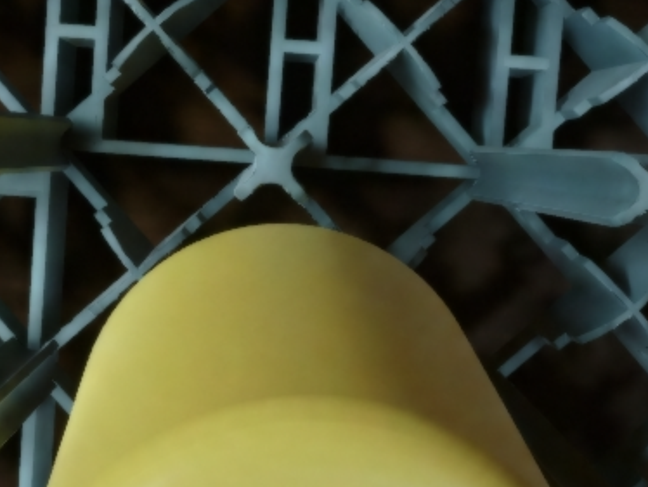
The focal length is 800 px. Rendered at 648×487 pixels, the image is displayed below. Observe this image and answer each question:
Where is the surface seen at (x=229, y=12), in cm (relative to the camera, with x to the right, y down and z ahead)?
(-2.4, -5.9, 19.7)

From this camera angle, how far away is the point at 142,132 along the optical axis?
0.653 ft

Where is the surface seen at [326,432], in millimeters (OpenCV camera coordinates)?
(0, 16, 70)

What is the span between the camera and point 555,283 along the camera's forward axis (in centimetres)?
21.2

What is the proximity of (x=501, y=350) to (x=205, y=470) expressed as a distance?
0.466ft

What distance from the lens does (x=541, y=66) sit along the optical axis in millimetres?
186

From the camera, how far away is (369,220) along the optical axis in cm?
20.6

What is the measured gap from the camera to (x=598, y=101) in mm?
175

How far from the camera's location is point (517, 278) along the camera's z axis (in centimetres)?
21.1

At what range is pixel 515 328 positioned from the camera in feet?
0.697

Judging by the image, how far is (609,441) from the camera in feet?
0.715

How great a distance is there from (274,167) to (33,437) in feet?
0.379

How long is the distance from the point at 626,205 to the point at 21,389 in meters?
0.124

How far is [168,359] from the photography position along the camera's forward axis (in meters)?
0.091

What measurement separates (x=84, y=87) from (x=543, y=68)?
0.112m

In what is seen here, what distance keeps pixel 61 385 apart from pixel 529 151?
11.9 centimetres

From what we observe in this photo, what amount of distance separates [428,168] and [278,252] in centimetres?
7.1

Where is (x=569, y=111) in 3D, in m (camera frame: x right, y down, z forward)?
(0.055, -0.030, 0.183)
